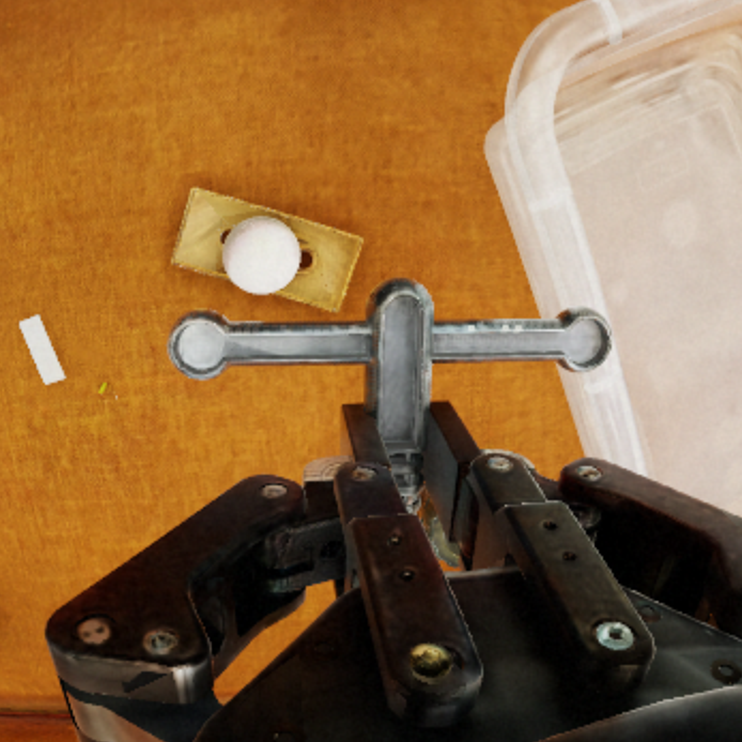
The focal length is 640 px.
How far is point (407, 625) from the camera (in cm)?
7.7
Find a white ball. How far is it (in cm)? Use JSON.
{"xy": [259, 266], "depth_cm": 28.6}
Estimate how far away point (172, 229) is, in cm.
32.1
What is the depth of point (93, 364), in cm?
33.5
